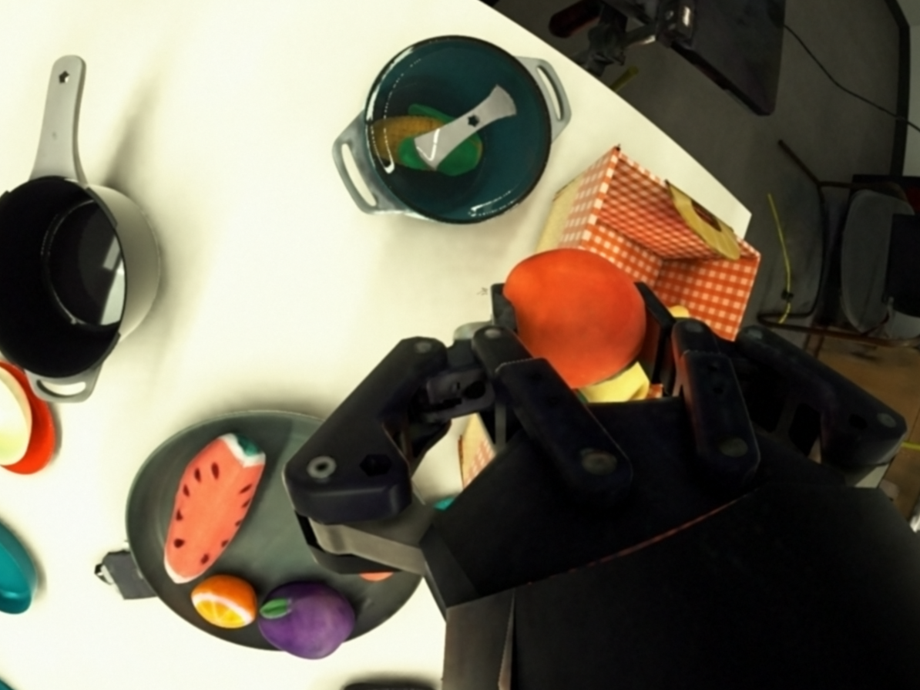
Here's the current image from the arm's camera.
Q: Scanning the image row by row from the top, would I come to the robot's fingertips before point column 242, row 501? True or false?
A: True
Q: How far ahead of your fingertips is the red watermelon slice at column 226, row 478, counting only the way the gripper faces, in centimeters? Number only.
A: 3
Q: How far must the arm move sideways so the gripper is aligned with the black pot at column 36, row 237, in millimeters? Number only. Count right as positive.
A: -341
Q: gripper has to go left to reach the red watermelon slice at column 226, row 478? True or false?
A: True
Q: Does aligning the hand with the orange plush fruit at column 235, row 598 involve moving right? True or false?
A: False
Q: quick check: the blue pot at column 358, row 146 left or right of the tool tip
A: left
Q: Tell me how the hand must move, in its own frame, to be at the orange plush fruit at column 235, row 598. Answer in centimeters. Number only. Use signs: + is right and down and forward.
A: [-23, 26, 1]
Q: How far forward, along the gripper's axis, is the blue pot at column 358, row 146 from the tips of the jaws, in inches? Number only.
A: 4
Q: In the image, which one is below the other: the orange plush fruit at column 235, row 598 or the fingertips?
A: The orange plush fruit at column 235, row 598
